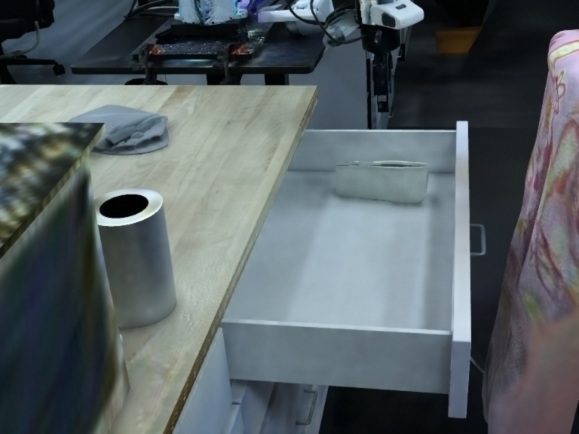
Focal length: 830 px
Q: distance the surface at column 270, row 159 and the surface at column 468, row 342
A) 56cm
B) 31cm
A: A)
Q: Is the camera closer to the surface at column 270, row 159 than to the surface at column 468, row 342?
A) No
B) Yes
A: A)
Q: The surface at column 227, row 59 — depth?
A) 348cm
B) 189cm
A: B)
